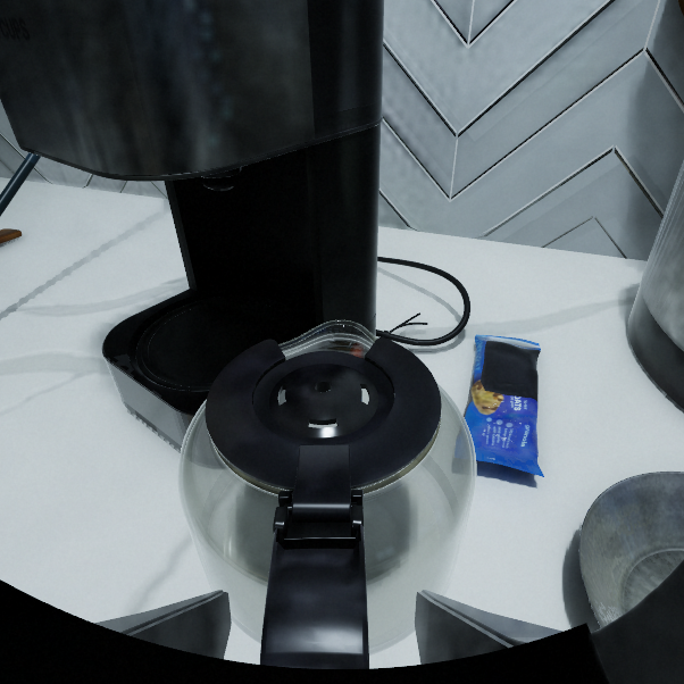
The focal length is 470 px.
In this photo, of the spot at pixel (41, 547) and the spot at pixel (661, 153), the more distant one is the spot at pixel (661, 153).
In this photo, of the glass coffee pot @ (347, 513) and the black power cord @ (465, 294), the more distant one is the black power cord.
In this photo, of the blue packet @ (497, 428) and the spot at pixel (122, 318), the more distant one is the spot at pixel (122, 318).
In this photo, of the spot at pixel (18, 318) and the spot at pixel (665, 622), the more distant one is the spot at pixel (18, 318).
